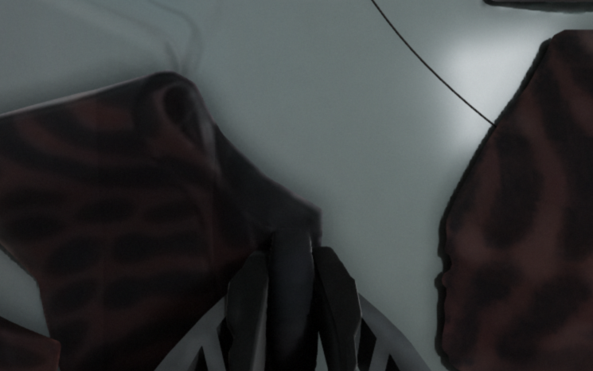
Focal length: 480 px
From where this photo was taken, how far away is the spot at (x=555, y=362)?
Approximately 11.5 cm

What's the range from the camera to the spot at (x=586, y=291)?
Approximately 11.4 cm

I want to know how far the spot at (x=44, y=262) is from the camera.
Approximately 12.4 cm

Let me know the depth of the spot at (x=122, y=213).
Approximately 12.2 cm

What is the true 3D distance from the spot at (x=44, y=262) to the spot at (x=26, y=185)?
Approximately 2.0 cm

